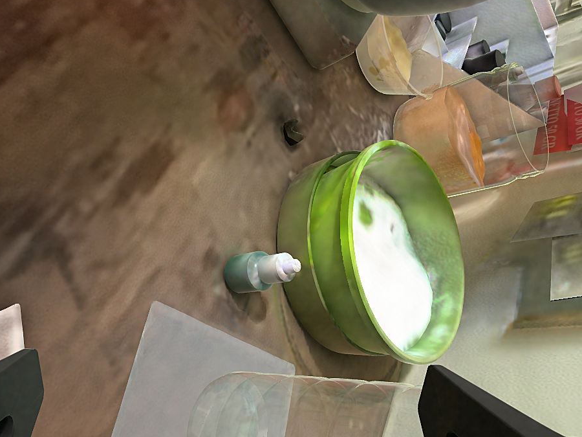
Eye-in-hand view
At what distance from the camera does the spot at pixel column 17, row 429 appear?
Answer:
0.093 m.
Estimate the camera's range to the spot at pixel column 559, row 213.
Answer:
0.419 m.
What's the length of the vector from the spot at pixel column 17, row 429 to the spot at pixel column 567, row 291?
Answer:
0.371 m.
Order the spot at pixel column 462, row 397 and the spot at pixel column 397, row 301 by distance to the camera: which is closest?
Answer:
The spot at pixel column 462, row 397.
